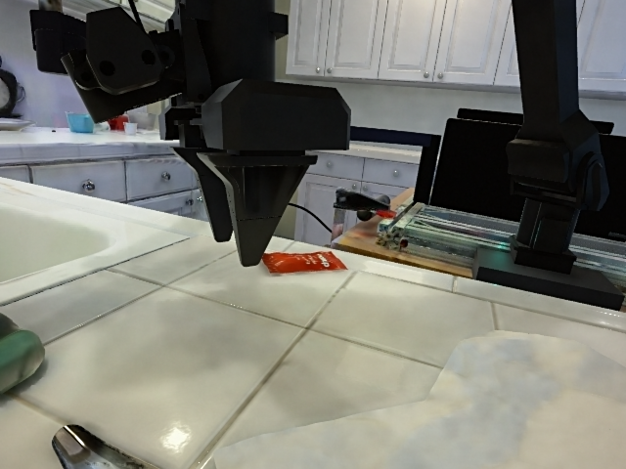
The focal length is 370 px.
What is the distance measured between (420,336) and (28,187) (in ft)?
1.767

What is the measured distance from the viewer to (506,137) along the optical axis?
2.332 ft

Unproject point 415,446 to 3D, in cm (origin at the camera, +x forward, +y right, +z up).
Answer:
(13.6, 3.8, -7.8)

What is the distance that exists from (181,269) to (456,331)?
0.207 meters

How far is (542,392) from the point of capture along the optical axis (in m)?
0.175

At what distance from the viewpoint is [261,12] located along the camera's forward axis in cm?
20.1

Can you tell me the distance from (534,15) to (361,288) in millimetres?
294

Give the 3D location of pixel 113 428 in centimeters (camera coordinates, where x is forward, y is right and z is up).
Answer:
(14.2, -7.7, -7.5)

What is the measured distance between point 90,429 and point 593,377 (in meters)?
0.232

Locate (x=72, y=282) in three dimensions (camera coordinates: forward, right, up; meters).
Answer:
(0.252, -0.165, -0.033)

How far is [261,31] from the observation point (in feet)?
0.666

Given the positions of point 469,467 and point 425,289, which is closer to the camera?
point 469,467

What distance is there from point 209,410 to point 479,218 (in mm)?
638

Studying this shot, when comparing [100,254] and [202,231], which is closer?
[100,254]

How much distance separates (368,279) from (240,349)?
0.459 feet

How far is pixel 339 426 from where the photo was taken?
0.486ft

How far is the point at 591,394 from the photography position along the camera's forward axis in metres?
0.172

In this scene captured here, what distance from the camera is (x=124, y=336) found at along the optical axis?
199 mm

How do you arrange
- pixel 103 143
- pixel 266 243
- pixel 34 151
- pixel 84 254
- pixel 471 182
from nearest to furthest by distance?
pixel 266 243, pixel 84 254, pixel 471 182, pixel 34 151, pixel 103 143

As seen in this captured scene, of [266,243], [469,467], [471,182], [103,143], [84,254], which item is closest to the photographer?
[469,467]

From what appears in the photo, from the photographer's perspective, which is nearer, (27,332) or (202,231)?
(27,332)

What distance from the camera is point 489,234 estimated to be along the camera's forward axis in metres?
0.560

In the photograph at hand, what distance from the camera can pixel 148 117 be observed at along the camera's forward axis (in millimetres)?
1956
